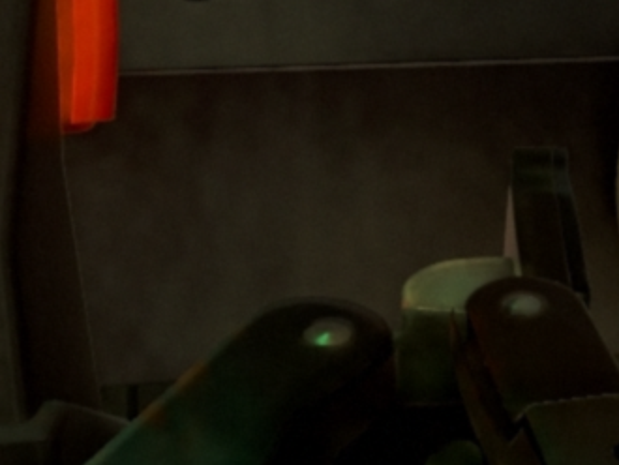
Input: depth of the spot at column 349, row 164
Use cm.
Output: approximately 19.8 centimetres
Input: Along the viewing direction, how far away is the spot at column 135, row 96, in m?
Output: approximately 0.196 metres
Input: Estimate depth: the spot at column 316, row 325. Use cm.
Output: approximately 12.1 centimetres
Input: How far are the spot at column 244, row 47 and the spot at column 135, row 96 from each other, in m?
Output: approximately 0.023 metres
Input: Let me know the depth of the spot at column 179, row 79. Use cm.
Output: approximately 19.6 centimetres
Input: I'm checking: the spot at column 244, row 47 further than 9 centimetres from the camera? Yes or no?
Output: yes
